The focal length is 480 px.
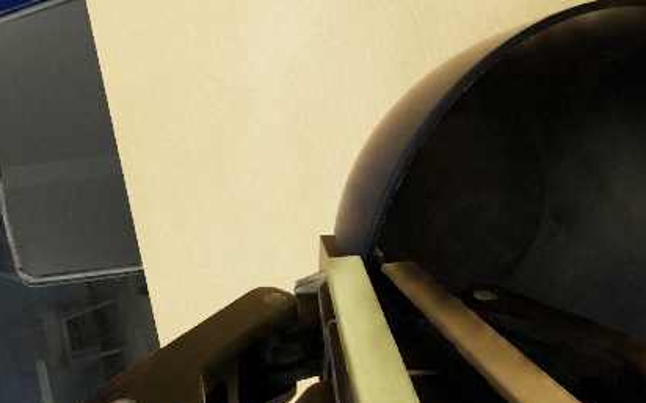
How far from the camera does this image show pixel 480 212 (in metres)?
0.234

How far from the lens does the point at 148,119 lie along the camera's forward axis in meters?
0.618

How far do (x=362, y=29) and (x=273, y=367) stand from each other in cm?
29.6

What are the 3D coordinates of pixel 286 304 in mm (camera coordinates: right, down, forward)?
(-10, 25, 119)

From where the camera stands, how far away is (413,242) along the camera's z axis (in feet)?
0.734

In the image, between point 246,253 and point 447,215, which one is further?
point 246,253

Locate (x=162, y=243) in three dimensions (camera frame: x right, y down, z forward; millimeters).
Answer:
(-229, 59, 648)

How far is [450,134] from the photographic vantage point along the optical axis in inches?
8.48

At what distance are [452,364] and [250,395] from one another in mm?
51

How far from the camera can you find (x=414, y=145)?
0.134 meters

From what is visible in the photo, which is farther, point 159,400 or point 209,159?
point 209,159

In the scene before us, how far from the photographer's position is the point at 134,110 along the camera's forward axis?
0.643 metres

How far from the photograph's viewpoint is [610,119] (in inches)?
8.86

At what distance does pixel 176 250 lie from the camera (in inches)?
24.47

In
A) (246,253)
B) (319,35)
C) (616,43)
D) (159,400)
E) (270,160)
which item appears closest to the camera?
(159,400)

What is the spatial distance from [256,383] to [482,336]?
0.191ft

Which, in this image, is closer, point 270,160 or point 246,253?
point 270,160

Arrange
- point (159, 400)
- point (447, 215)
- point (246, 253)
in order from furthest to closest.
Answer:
point (246, 253)
point (447, 215)
point (159, 400)

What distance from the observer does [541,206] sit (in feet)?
0.813

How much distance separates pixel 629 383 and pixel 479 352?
0.037 meters

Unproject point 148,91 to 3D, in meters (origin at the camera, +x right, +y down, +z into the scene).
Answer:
(-0.237, -0.147, 0.606)

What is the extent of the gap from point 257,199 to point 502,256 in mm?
281

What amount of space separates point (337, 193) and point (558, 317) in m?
0.290
